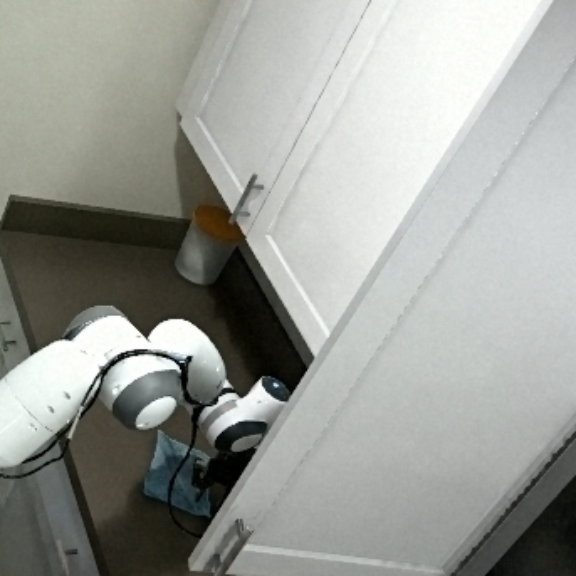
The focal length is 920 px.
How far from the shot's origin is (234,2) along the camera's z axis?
215.1 cm

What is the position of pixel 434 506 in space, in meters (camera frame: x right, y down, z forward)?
(0.206, 0.308, 1.289)

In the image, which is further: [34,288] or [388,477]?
[34,288]

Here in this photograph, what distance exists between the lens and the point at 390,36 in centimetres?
169.5

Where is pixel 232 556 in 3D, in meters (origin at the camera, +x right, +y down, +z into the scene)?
(-0.072, 0.350, 1.197)

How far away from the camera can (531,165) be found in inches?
37.21

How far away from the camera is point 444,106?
156.4cm

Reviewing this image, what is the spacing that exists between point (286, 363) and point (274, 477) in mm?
1240

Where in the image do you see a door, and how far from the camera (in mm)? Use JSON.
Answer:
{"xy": [249, 116], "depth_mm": 2073}

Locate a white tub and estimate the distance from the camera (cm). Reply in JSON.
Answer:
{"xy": [205, 227], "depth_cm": 252.4}

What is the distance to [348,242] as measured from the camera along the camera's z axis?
1.746 m

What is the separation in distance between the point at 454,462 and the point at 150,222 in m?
1.553

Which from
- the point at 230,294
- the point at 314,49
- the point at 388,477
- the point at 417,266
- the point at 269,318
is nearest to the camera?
the point at 417,266

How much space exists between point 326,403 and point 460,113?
654 mm

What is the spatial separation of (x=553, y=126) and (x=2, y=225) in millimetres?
1797

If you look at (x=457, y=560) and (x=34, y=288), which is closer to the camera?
(x=457, y=560)

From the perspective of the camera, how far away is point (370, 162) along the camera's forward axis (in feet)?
5.619

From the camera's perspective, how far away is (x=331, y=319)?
1769 mm

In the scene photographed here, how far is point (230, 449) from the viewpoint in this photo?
1.726m
